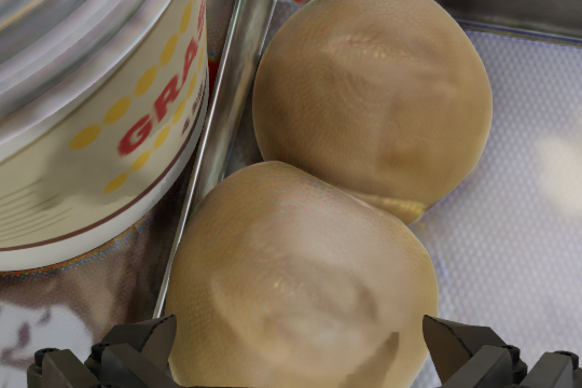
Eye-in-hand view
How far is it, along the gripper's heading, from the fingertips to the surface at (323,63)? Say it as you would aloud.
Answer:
Four centimetres
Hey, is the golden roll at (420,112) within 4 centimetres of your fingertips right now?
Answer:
No
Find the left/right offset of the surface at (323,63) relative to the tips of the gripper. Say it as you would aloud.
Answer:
One centimetre to the right
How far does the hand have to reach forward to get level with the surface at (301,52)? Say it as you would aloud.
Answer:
Five centimetres
